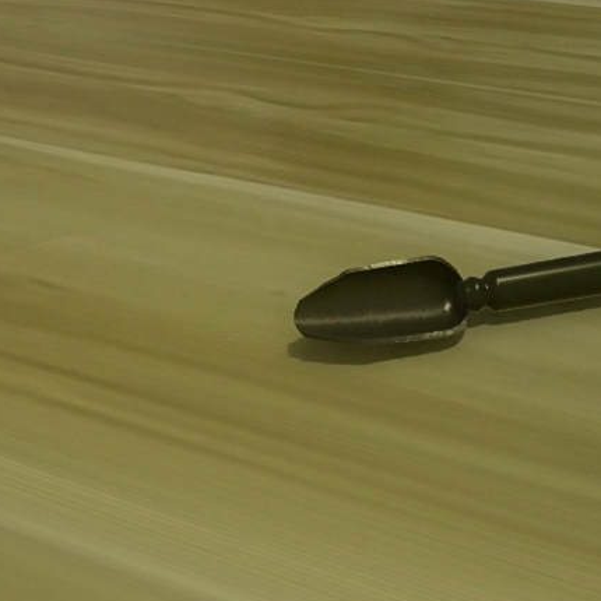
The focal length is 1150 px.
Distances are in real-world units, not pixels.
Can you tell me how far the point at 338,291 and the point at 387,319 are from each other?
16mm

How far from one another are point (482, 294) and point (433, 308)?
0.015m

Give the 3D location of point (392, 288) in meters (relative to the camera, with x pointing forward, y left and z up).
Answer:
(0.316, -0.025, 0.003)

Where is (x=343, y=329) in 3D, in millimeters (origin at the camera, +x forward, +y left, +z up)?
(308, -11, -8)

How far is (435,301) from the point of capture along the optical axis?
1.048 feet

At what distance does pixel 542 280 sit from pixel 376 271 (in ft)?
0.150

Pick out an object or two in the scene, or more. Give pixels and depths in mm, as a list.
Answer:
- black tea scoop (397, 303): 316 mm

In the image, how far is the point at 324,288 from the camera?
30.8 centimetres

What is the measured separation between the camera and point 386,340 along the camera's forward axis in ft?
0.994

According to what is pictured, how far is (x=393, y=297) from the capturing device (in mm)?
316

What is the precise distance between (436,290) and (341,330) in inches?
1.26

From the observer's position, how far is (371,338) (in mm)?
305

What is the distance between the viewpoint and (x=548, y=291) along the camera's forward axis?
0.313 m

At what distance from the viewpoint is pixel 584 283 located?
315 mm

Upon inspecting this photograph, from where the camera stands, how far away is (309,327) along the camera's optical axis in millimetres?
306
